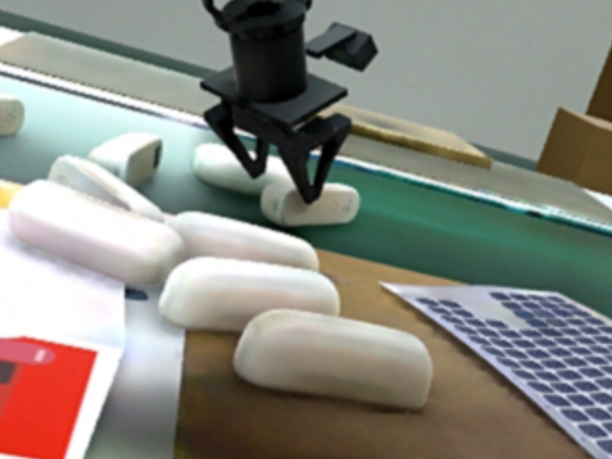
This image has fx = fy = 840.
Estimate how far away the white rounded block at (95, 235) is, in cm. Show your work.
Real span ≈ 4.3 cm
Edges: (83, 268), (107, 203)
Span in pixels = √((107 - 83)² + (268 - 203)²) = 69 px
Distance from the camera = focal length × real span / span in pixels = 840 × 4.3 / 69 = 52.3 cm
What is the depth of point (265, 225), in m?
0.710
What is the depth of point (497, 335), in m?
0.612
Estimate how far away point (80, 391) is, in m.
0.378
